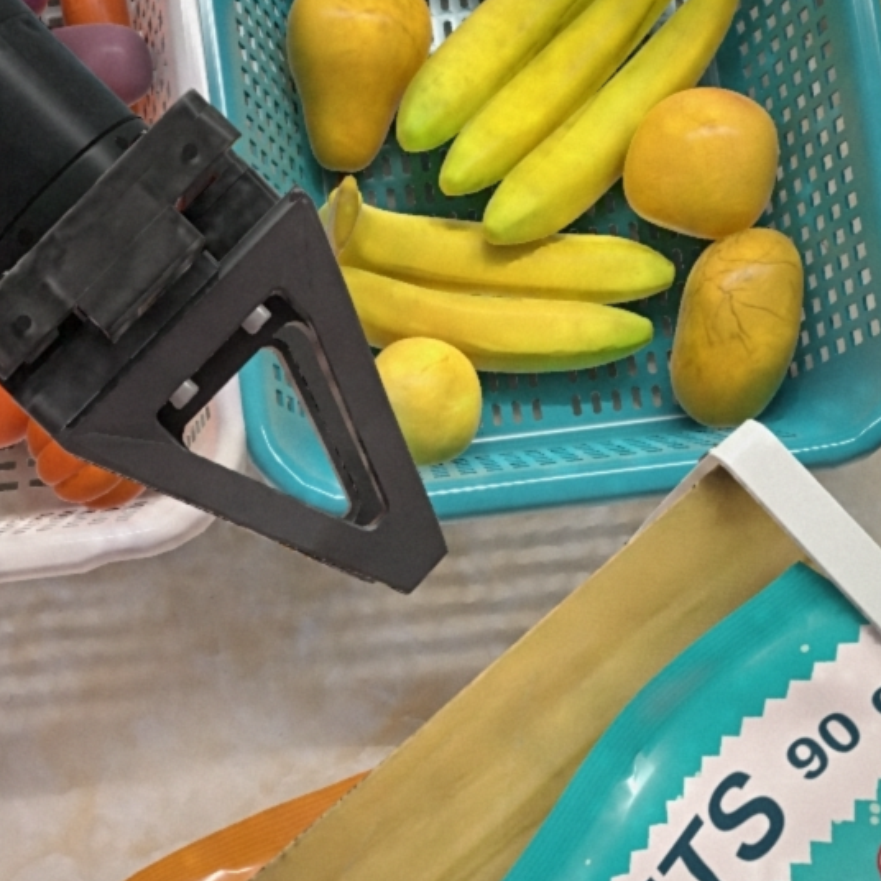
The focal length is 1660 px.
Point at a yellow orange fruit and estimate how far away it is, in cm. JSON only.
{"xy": [367, 13], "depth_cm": 70.6}
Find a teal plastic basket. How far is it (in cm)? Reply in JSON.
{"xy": [816, 428], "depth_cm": 65.8}
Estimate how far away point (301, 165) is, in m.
0.74
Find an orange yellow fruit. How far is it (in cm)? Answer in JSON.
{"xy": [691, 142], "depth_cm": 68.6}
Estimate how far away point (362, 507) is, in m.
0.39
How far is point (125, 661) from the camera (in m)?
0.74
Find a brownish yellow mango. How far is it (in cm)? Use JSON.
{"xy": [745, 318], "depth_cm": 68.6}
